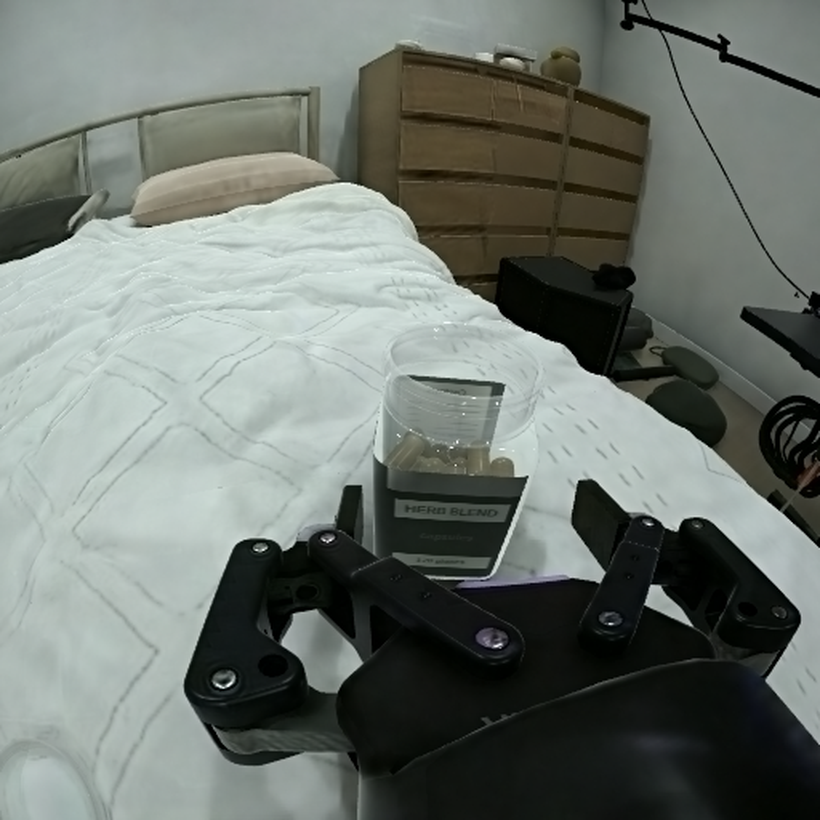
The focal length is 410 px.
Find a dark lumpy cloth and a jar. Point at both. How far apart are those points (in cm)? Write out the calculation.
Dark lumpy cloth: at (627, 276), depth ≈ 139.1 cm
Jar: at (473, 373), depth ≈ 19.7 cm
Gap across the image ≈ 96.9 cm
Depth gap = 139.1 - 19.7 = 119.4 cm
Distance = √(gap across the image² + depth gap²) = √(96.9² + 119.4²) = 153.8 cm
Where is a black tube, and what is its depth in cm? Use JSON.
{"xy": [662, 369], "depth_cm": 168.2}
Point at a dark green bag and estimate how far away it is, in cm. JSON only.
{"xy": [697, 378], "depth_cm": 162.1}
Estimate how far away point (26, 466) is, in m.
0.204
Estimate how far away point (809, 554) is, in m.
0.154
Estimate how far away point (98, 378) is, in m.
0.258
